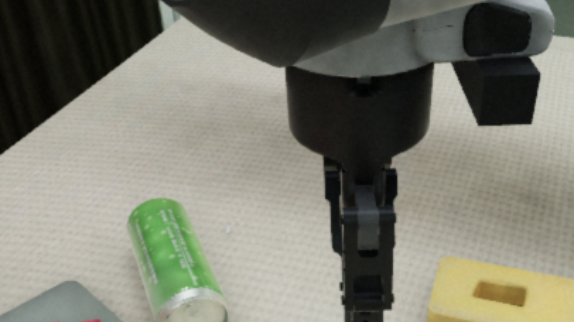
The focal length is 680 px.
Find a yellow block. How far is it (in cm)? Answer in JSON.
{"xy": [460, 307], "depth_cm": 52.1}
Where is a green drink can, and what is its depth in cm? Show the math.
Position in the image: (183, 302)
Opposite edges: (144, 287), (208, 259)
Apparent span = √((208 − 144)² + (287 − 259)²) = 70 px
Actual span ≈ 5.4 cm
Distance = focal length × actual span ÷ apparent span = 680 × 5.4 ÷ 70 = 52.5 cm
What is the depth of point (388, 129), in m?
0.33
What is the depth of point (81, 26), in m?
1.18
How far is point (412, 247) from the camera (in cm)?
62.5
